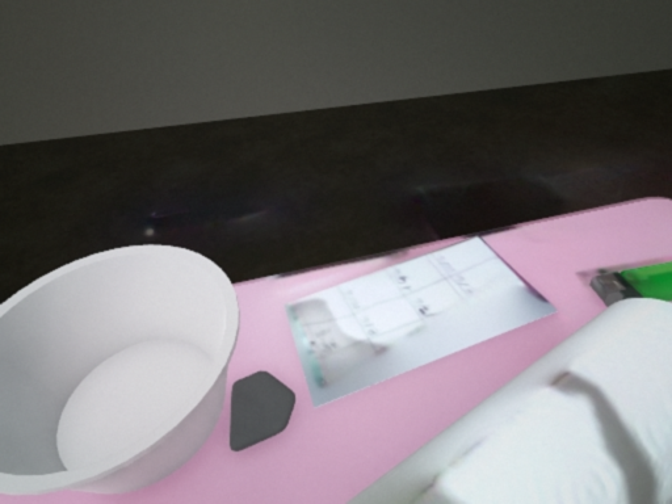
farther-by the white tub at pixel (142, 323) vs the flat dark grey polygon at pixel (260, 403)	4 centimetres
farther-by point (324, 358) vs point (668, 460)	11 centimetres
farther-by point (205, 326) vs point (621, 394)	10 centimetres
farther-by the printed paper sheet at pixel (390, 331) vs point (592, 427)	12 centimetres
camera range to point (244, 387)	25 centimetres
